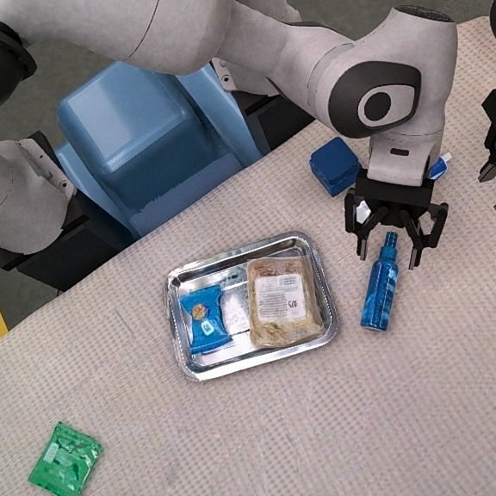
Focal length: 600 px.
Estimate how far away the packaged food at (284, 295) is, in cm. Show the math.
Physical span ≈ 13.5 cm
Endpoints: (281, 257), (288, 345)
Span in pixels = √((288 - 281)² + (345 - 257)²) = 88 px
Depth = focal length · physical span / span in pixels = 600 · 13.5 / 88 = 92.0 cm
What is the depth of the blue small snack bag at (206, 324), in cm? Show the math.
Physical span ≈ 10.0 cm
Endpoints: (198, 289), (212, 349)
Span in pixels = √((212 - 198)² + (349 - 289)²) = 62 px
Depth = focal length · physical span / span in pixels = 600 · 10.0 / 62 = 96.8 cm
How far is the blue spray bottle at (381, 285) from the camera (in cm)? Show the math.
Physical span ≈ 13.1 cm
Endpoints: (372, 331), (389, 246)
Span in pixels = √((389 - 372)² + (331 - 246)²) = 87 px
Depth = focal length · physical span / span in pixels = 600 · 13.1 / 87 = 90.3 cm
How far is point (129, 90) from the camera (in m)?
1.08
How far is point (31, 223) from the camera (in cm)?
97.6
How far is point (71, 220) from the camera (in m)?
1.03
